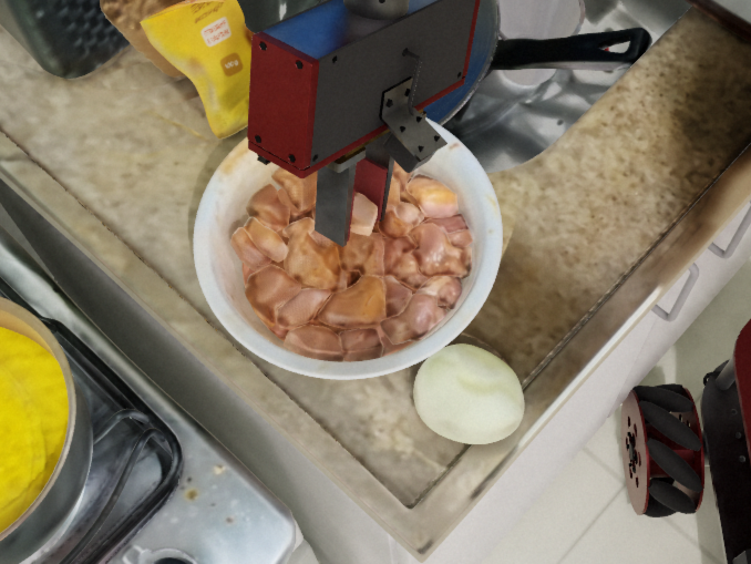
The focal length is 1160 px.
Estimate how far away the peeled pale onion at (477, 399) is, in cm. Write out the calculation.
True size ≈ 7.6 cm
Edges: (418, 370), (520, 421)
Size in the image = √((520 - 418)² + (421 - 370)²) = 114 px
Distance = focal length × true size / size in the image = 1160 × 7.6 / 114 = 77.3 cm
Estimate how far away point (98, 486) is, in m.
0.793
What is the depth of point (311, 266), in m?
0.790
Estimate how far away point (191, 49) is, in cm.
83.6
